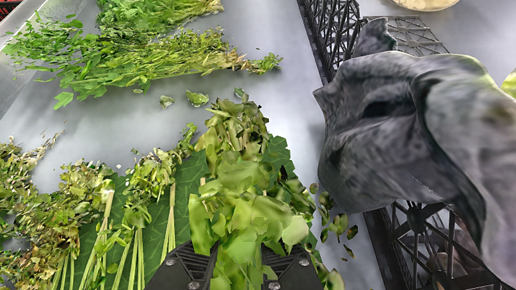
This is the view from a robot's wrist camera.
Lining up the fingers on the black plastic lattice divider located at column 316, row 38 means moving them 0.111 m right and 0.237 m up.
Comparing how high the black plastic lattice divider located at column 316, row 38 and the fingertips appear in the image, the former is higher.
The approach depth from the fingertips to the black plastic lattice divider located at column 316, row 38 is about 0.269 m.
